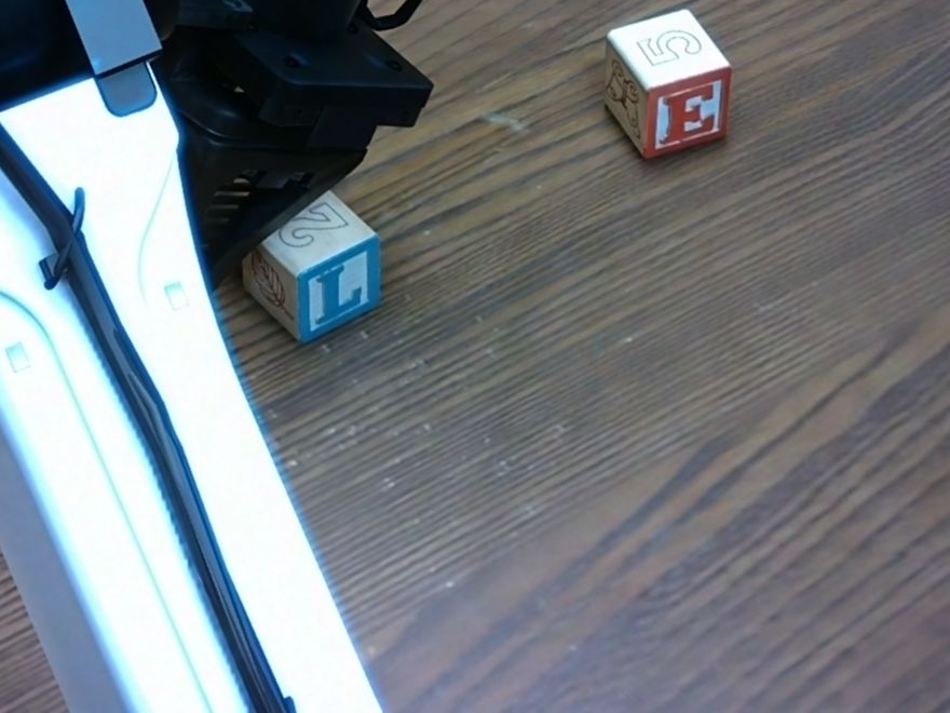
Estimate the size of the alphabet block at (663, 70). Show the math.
Physical size ≈ 4.2 cm
Edges: (649, 19), (685, 146)
Size in pixels = sqrt((685 - 649)^2 + (146 - 19)^2) = 132 px
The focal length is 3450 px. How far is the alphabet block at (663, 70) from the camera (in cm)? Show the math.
Distance = focal length * physical size / size in pixels = 3450 * 4.2 / 132 = 109.8 cm
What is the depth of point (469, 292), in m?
1.053
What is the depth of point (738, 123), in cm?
110.7
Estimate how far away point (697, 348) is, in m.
1.035
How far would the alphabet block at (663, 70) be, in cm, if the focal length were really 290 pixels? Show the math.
Distance = focal length * physical size / size in pixels = 290 * 4.2 / 132 = 9.2 cm
